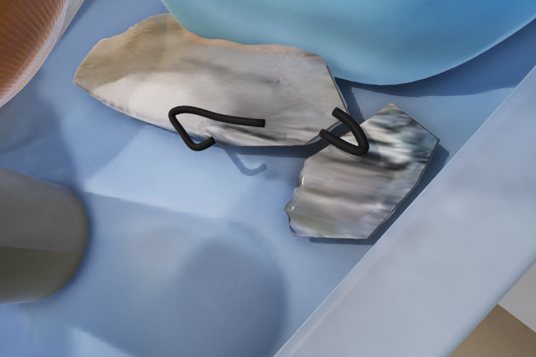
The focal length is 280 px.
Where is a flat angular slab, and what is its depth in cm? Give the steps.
Pixel: (359, 201)
Opposite edges: (306, 237), (410, 116)
Apparent size = √((410 − 306)² + (237 − 116)²) = 160 px
Physical size ≈ 6.5 cm
Distance = focal length × physical size ÷ apparent size = 280 × 6.5 ÷ 160 = 11.4 cm
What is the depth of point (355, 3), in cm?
9.3
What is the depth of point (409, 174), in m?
0.111
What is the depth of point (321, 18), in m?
0.104
